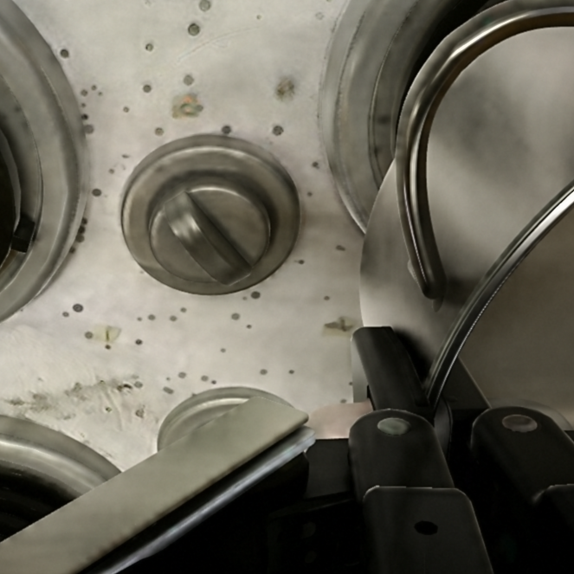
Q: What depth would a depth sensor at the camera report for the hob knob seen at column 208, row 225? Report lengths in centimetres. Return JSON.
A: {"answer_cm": 25.7}
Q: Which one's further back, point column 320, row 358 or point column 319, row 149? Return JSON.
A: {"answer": "point column 320, row 358"}
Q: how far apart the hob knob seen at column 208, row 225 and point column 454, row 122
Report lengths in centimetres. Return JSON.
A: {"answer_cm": 10.8}
